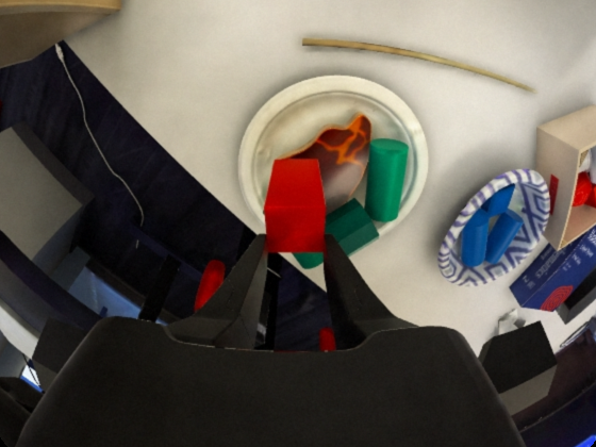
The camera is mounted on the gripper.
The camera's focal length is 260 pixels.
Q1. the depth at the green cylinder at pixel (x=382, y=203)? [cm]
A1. 18.8

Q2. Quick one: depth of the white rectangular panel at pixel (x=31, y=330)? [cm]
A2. 12.8

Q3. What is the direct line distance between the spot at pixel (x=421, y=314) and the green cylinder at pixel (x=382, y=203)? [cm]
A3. 24.8

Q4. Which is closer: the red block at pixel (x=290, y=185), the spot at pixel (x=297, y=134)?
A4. red block at pixel (x=290, y=185)

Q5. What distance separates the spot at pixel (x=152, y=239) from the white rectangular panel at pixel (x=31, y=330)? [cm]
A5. 111.6

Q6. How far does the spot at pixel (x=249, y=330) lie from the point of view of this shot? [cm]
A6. 10.2

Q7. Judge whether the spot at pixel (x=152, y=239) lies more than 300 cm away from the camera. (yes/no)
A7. no

